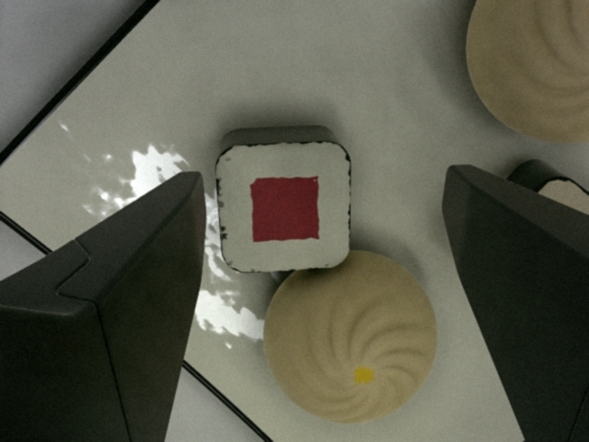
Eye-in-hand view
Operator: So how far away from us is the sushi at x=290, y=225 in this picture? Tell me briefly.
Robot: The sushi at x=290, y=225 sits about 179 millimeters away.
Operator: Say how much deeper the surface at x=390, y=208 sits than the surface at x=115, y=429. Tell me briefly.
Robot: The surface at x=390, y=208 sits 140 millimeters further back.
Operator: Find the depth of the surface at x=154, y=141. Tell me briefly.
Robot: Maybe 189 millimeters.
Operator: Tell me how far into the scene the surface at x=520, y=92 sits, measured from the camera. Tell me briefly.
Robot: It's 157 millimeters away.
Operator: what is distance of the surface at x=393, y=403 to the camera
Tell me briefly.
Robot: Its depth is about 188 millimeters.
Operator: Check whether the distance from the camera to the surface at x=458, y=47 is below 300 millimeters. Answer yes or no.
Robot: yes
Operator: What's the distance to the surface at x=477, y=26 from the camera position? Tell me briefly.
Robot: It's about 163 millimeters away.
